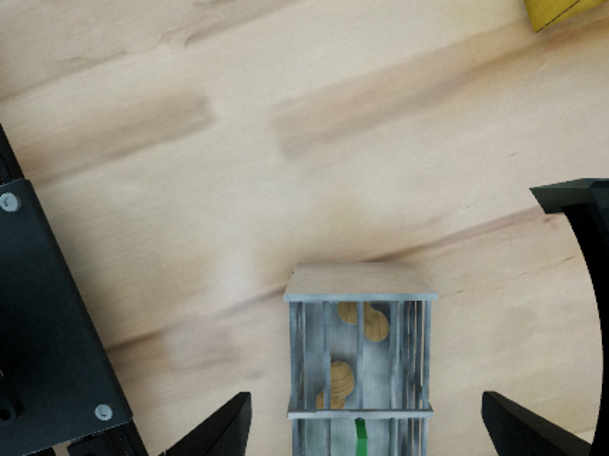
Need depth of pixel (57, 166) from the camera. [centimetres] Answer: Looks like 18.0 cm.
Estimate the distance between the camera and pixel (173, 67). [centimetres] Answer: Looks like 17.0 cm.
Can you tell how far pixel (508, 173) is from the camera? [centimetres] Answer: The camera is 16.4 cm from pixel (508, 173).
Checking: how far is pixel (431, 366) from my camera right now? [centimetres] Answer: It's about 17.9 cm away.
How far is pixel (173, 67) from pixel (508, 173)? [centimetres] Answer: I get 18.2 cm.
How long would a straight line from pixel (293, 254) to pixel (57, 166) be? [centimetres] Answer: It's about 13.3 cm.
Estimate the distance between the camera and pixel (166, 54). [centimetres] Answer: Estimated at 16.9 cm.
What's the camera depth reading for pixel (347, 257)? [centimetres] Answer: Approximately 17.5 cm.
